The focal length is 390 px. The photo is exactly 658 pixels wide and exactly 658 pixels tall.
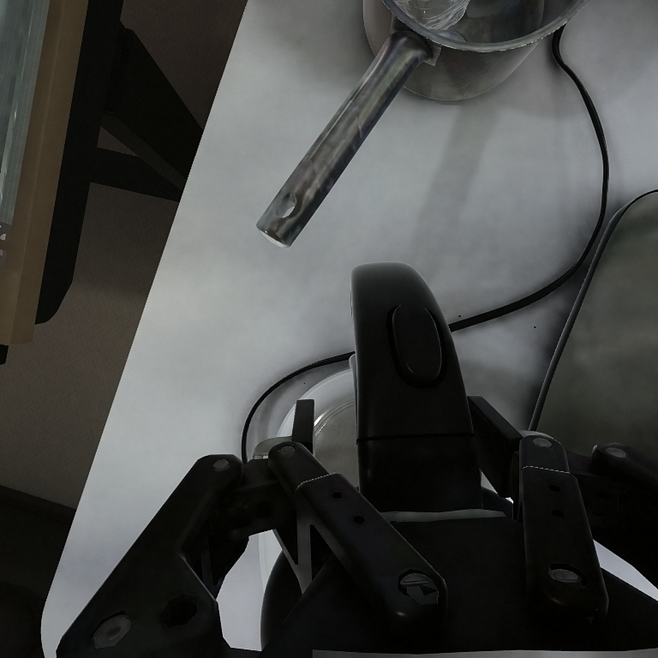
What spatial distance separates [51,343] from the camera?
106.7cm

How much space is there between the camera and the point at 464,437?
0.127 m

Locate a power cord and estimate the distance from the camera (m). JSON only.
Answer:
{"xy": [559, 61], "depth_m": 0.298}

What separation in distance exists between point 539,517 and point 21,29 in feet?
1.467

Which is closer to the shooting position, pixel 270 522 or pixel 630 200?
pixel 270 522

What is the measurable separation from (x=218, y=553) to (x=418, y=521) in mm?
56

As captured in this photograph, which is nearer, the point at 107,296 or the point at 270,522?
the point at 270,522

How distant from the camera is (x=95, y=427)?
1.076 metres

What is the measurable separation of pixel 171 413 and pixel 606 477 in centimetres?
29.5

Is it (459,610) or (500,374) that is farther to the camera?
(500,374)

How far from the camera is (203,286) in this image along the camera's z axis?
1.032ft

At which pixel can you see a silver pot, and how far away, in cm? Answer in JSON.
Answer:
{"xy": [488, 39], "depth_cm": 30.2}

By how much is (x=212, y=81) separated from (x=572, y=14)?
1042 millimetres

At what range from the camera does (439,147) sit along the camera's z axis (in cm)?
30.9

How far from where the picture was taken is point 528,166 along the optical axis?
30.9 centimetres

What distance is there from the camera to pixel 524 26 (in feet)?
0.989

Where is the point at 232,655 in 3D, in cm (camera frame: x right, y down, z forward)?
(-1.6, 5.6, 6.7)

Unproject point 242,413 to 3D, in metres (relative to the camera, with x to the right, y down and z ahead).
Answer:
(-0.071, 0.069, 0.318)

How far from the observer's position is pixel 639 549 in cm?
10.6
